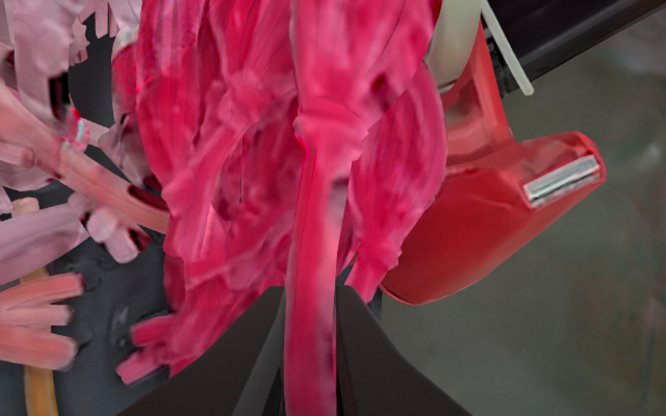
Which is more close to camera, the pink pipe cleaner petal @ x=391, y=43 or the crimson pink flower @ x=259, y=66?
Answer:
the pink pipe cleaner petal
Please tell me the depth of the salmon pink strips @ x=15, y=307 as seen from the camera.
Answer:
approximately 0.195m
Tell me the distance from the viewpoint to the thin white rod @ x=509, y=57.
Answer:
approximately 0.338m
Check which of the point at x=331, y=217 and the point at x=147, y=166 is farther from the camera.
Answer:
the point at x=147, y=166
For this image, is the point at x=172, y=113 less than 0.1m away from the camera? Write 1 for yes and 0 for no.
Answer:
0
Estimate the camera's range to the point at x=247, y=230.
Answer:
approximately 0.186m
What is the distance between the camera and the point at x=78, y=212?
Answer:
approximately 0.180m
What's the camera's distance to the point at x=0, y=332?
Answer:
approximately 0.188m
